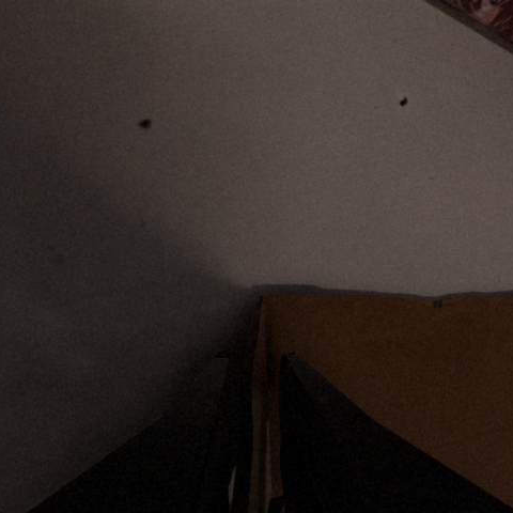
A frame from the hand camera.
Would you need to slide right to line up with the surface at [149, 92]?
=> No
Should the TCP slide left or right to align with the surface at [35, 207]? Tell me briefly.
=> Measured against the claw, the surface at [35, 207] lies left.
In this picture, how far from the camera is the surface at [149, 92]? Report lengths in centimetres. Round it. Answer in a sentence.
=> In this image, the depth of the surface at [149, 92] is roughly 8 centimetres.
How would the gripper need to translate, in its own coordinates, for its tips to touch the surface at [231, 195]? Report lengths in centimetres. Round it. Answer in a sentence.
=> The fingertips will meet the surface at [231, 195] after a gripper-frame move of 1 centimetre left, 4 centimetres up and 3 centimetres forward.
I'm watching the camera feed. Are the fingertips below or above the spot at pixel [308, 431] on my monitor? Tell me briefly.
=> In the photo, the fingertips are above the spot at pixel [308, 431].
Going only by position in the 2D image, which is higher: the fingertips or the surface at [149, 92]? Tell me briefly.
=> In the 2D image, the surface at [149, 92] appears higher than the fingertips.
